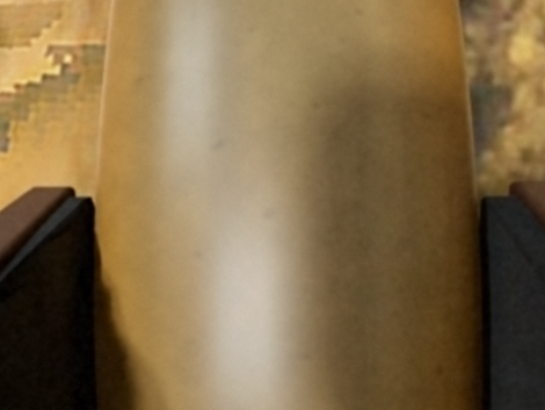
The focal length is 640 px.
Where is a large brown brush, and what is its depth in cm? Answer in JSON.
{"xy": [240, 163], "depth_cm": 4.7}
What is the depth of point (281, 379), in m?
0.044
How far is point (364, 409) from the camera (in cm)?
4.4
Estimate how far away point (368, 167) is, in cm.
4.7
